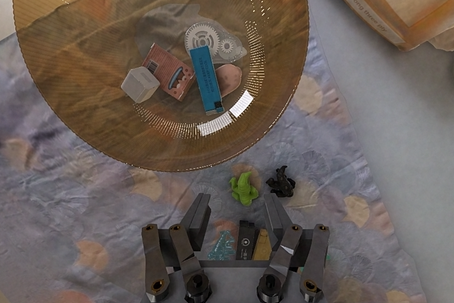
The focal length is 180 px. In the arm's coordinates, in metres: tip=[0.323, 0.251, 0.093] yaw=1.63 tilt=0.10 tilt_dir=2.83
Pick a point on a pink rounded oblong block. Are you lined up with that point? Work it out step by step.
Pink rounded oblong block: at (226, 71)
Spot straight below the gripper: (236, 182)
Offset right in the image ≈ -0.013 m
Offset up in the image ≈ 0.149 m
Image right, in the arm's axes = (cos(yaw), sin(yaw)) = (cos(1.63), sin(1.63)) = (-0.059, 0.998)
Image up, in the arm's axes = (-sin(yaw), cos(yaw)) = (-0.998, -0.059)
Move = offset right × image right + offset up × image up = -0.013 × (-0.059, 0.998) + 0.149 × (-0.998, -0.059) = (-0.148, -0.022) m
Target = tip + move = (0.323, 0.251) + (-0.148, -0.022) = (0.175, 0.229) m
Distance to move = √((-0.148)² + (-0.022)²) = 0.150 m
Lined up (within 0.02 m)? 0.150 ≥ 0.02, so no
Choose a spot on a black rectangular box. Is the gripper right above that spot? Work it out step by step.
Black rectangular box: at (245, 241)
Spot straight below the gripper: (236, 182)
Offset right in the image ≈ 0.014 m
Offset up in the image ≈ -0.094 m
Image right, in the arm's axes = (cos(yaw), sin(yaw)) = (cos(1.63), sin(1.63)) = (-0.059, 0.998)
Image up, in the arm's axes = (-sin(yaw), cos(yaw)) = (-0.998, -0.059)
Move = offset right × image right + offset up × image up = 0.014 × (-0.059, 0.998) + (-0.094) × (-0.998, -0.059) = (0.093, 0.020) m
Target = tip + move = (0.323, 0.251) + (0.093, 0.020) = (0.416, 0.271) m
Distance to move = √(0.093² + 0.020²) = 0.095 m
Lined up (within 0.02 m)? 0.095 ≥ 0.02, so no
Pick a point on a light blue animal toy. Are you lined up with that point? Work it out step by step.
Light blue animal toy: at (221, 253)
Spot straight below the gripper: (236, 182)
Offset right in the image ≈ -0.022 m
Offset up in the image ≈ -0.104 m
Image right, in the arm's axes = (cos(yaw), sin(yaw)) = (cos(1.63), sin(1.63)) = (-0.059, 0.998)
Image up, in the arm's axes = (-sin(yaw), cos(yaw)) = (-0.998, -0.059)
Move = offset right × image right + offset up × image up = -0.022 × (-0.059, 0.998) + (-0.104) × (-0.998, -0.059) = (0.105, -0.016) m
Target = tip + move = (0.323, 0.251) + (0.105, -0.016) = (0.428, 0.235) m
Distance to move = √(0.105² + (-0.016)²) = 0.106 m
Lined up (within 0.02 m)? 0.106 ≥ 0.02, so no
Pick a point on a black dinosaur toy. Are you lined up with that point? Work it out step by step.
Black dinosaur toy: at (283, 191)
Spot straight below the gripper: (236, 182)
Offset right in the image ≈ 0.067 m
Offset up in the image ≈ -0.010 m
Image right, in the arm's axes = (cos(yaw), sin(yaw)) = (cos(1.63), sin(1.63)) = (-0.059, 0.998)
Image up, in the arm's axes = (-sin(yaw), cos(yaw)) = (-0.998, -0.059)
Move = offset right × image right + offset up × image up = 0.067 × (-0.059, 0.998) + (-0.010) × (-0.998, -0.059) = (0.006, 0.067) m
Target = tip + move = (0.323, 0.251) + (0.006, 0.067) = (0.329, 0.318) m
Distance to move = √(0.006² + 0.067²) = 0.067 m
Lined up (within 0.02 m)? 0.067 ≥ 0.02, so no
